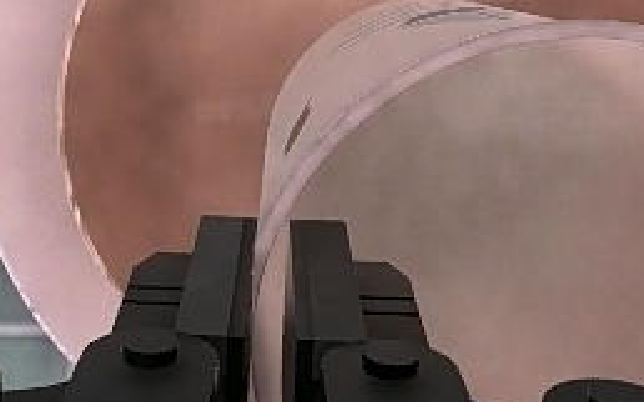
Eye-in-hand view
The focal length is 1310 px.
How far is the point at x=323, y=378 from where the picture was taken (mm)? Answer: 112 mm
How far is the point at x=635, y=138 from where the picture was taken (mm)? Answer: 196 mm
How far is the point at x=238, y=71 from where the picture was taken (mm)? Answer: 284 mm
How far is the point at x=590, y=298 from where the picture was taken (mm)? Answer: 205 mm
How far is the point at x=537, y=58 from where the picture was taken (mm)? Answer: 202 mm
